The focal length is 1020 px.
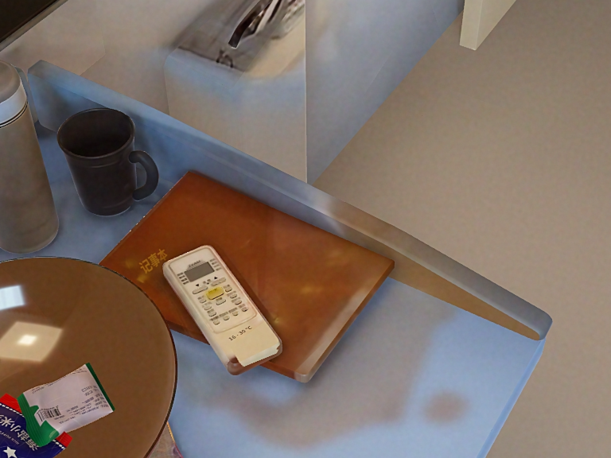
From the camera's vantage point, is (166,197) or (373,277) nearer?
(373,277)

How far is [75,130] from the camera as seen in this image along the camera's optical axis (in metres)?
1.082

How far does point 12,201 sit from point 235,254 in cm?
22.7

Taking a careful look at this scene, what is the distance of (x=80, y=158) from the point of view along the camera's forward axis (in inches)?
40.50

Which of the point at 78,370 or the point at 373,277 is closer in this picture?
the point at 78,370

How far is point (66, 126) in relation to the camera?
106.7 cm

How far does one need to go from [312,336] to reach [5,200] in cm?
33.4

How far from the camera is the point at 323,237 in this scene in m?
1.040

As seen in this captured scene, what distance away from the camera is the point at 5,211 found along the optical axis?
1.020 m

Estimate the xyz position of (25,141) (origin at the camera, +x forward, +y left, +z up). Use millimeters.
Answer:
(976, 269, 84)

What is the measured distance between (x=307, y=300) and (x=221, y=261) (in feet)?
0.305

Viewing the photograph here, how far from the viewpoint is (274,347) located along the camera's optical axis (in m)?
0.925

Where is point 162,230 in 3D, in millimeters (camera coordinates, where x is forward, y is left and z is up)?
(1051, 148, -2)

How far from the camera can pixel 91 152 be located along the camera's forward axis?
3.641ft

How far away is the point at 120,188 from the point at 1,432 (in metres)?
0.310

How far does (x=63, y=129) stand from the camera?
106.2cm

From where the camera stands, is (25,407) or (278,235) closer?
(25,407)
